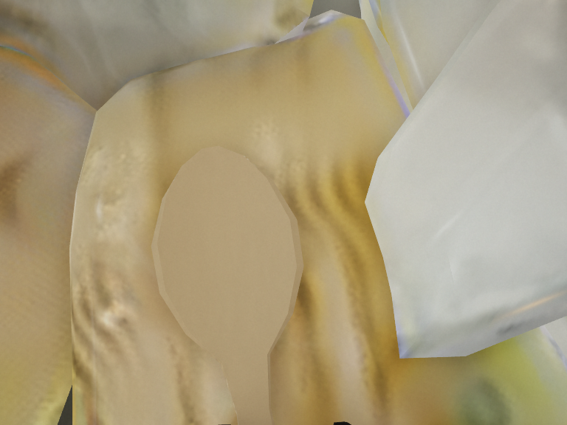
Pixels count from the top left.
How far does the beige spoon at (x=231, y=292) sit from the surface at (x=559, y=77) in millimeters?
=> About 78 mm.
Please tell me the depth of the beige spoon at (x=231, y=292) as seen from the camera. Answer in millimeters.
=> About 112 mm.
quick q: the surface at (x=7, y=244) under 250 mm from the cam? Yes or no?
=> Yes.
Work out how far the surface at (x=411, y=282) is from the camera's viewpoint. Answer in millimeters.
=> About 110 mm.
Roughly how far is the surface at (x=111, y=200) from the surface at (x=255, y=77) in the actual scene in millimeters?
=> About 45 mm.
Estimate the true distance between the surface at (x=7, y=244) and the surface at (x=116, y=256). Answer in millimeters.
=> About 30 mm.
